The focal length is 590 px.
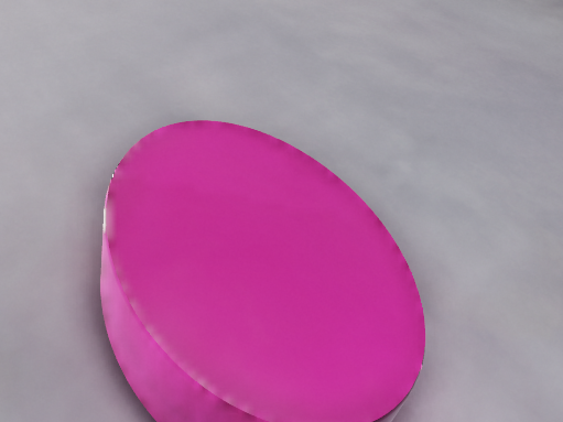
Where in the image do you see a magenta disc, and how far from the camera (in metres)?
[215,292], 0.074 metres

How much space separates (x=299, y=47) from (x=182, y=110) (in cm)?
5.0

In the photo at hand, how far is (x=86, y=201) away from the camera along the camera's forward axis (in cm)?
10.1

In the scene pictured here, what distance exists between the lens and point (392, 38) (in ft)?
0.60

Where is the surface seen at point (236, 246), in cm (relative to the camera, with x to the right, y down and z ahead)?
(-0.6, 0.5, 8.0)

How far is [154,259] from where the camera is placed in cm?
7.5

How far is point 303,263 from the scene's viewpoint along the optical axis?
81 mm

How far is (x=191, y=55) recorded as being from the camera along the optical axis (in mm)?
146

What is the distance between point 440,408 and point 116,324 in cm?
4.8

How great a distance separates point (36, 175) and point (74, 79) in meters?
0.03

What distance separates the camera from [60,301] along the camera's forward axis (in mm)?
86

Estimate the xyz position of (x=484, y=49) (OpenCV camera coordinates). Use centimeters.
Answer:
(6.7, -5.4, 19.4)

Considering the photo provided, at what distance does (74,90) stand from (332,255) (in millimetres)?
72

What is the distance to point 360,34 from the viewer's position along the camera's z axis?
0.18 metres

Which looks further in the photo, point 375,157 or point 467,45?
point 467,45

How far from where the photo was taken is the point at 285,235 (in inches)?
3.32
